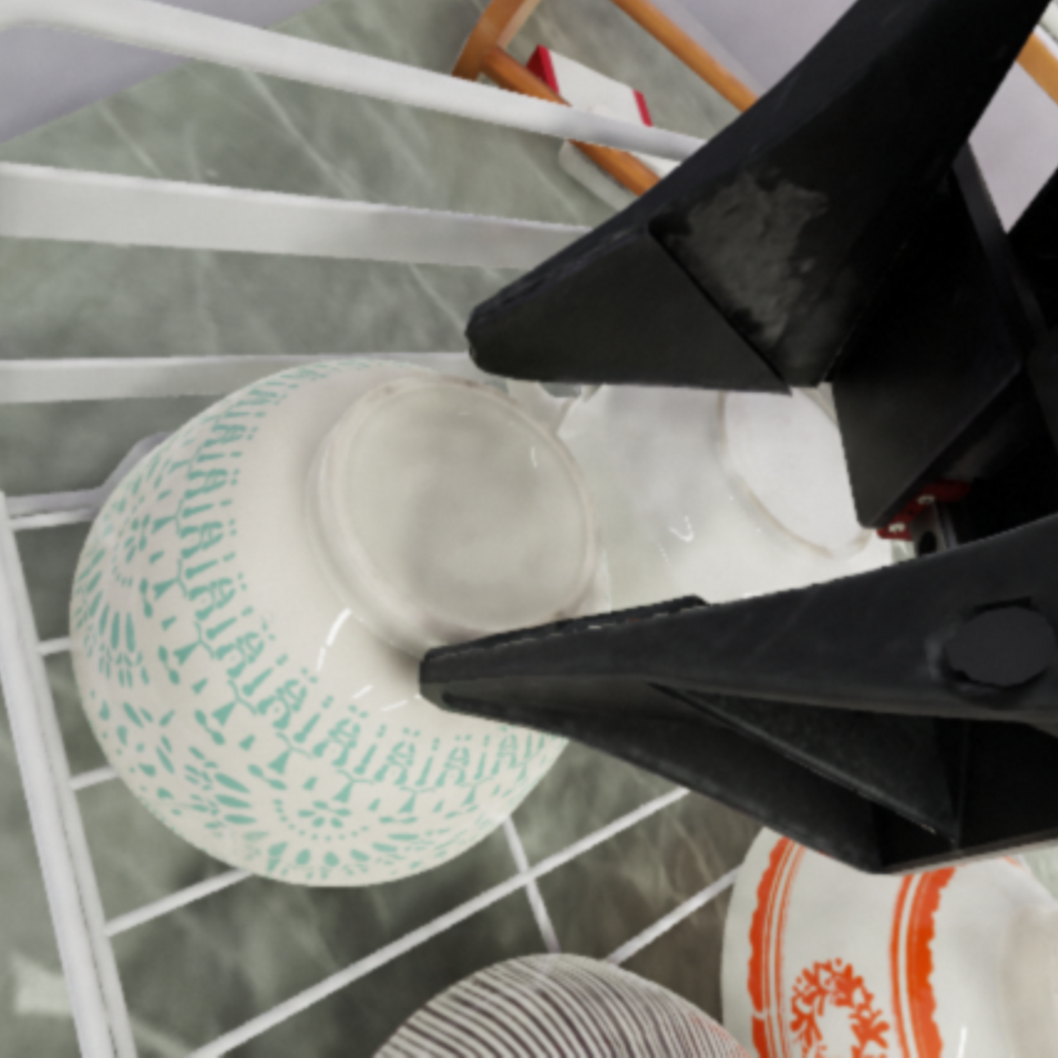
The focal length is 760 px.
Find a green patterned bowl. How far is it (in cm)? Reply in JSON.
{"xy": [207, 694], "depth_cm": 12.4}
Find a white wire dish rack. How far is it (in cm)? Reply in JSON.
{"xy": [63, 204], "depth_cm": 12.0}
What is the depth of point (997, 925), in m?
0.176
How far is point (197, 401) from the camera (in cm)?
23.4
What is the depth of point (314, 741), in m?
0.123
